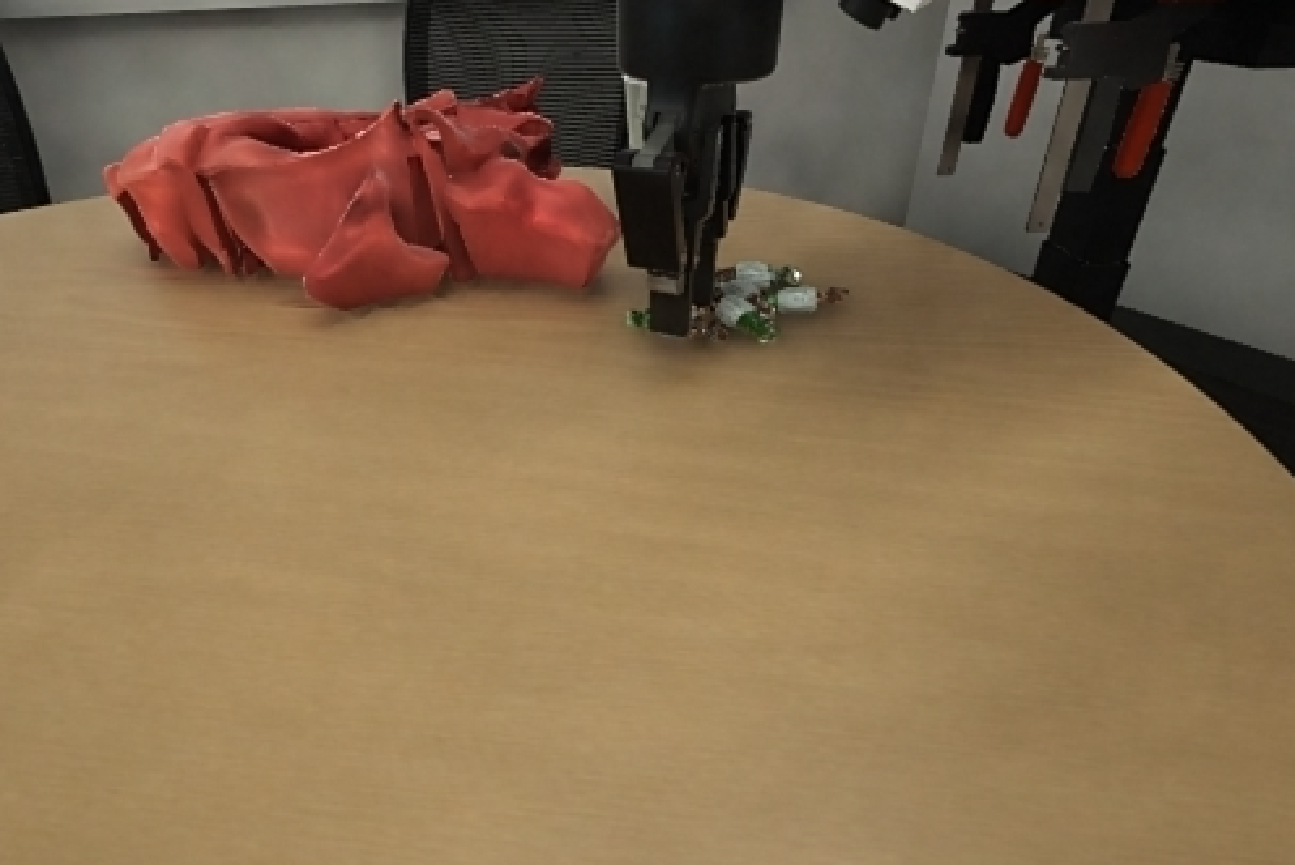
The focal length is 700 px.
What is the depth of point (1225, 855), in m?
0.161
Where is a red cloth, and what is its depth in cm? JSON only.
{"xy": [241, 194], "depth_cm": 42.2}
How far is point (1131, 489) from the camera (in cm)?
27.6
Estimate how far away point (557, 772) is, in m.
0.179
